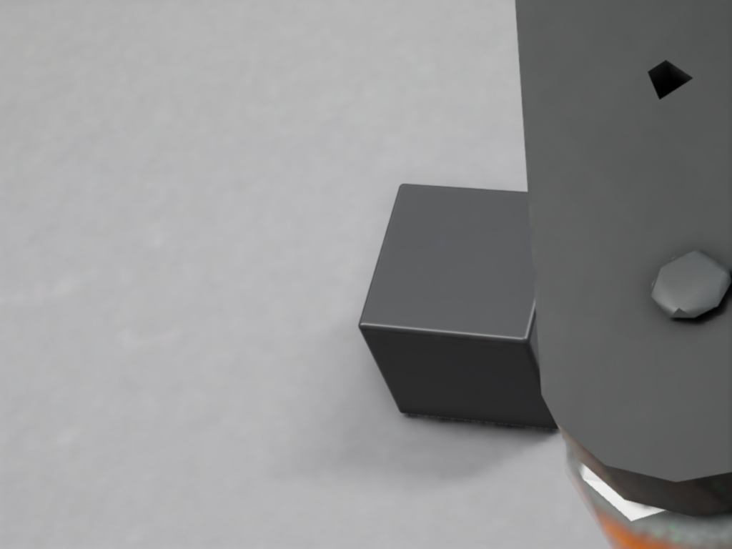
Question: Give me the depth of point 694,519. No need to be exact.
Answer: 17 cm

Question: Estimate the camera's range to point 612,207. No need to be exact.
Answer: 18 cm

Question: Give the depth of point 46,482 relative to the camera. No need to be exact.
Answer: 49 cm

